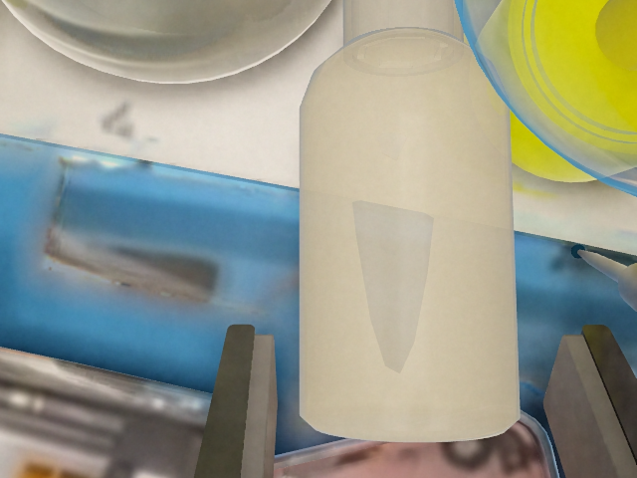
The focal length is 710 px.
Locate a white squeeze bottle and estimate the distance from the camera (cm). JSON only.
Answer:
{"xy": [443, 347], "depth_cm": 10.3}

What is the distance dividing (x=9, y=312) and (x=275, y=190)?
5.7 centimetres

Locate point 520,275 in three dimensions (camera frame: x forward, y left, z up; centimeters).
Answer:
(13.9, -3.9, -0.7)

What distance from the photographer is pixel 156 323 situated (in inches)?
5.45

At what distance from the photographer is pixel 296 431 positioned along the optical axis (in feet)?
0.451

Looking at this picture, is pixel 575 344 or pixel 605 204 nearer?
pixel 575 344

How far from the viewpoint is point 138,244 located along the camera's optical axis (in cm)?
13.9

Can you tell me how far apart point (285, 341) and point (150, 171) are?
1.67 inches

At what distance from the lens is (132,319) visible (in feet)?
0.454

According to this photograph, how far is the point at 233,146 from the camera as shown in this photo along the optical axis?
0.468 feet

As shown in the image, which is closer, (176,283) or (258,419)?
(258,419)

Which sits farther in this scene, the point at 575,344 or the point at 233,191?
the point at 233,191

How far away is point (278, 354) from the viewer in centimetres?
13.8

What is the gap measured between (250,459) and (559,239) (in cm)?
7.8

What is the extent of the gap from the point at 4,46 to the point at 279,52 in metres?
0.056

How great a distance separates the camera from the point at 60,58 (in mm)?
144

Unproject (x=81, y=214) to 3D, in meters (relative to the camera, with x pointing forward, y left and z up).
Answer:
(0.139, 0.047, 0.005)

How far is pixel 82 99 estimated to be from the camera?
0.143m
